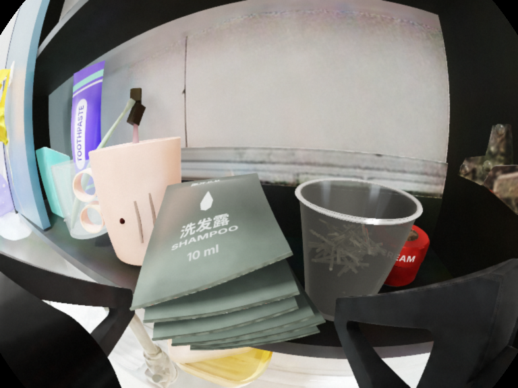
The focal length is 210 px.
For alignment with the blue grey cabinet door at [21, 192], what lateral step should the arm take? Round it.
left by 38 cm
For alignment with the steel tap at [159, 376], what lateral step should the arm take? Round it.
left by 14 cm
For alignment with the purple toothpaste tube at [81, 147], what lateral step should the arm take? Round it.
left by 19 cm
For alignment with the pink cup at [128, 223], what lateral step should the arm take? Round it.
left by 8 cm
